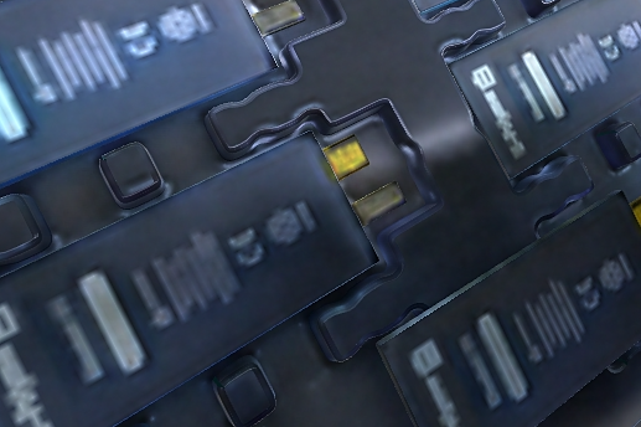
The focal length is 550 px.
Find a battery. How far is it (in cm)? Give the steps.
Pixel: (604, 303)
Edges: (499, 263), (580, 389)
Span in the image = sqrt((580 - 499)^2 + (389 - 263)^2) = 150 px
Real span: about 4.4 cm
Distance from the camera = focal length * real span / span in the image = 550 * 4.4 / 150 = 16.1 cm
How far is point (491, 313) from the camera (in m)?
0.16
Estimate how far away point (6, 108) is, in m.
0.13
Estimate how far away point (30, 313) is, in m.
0.13
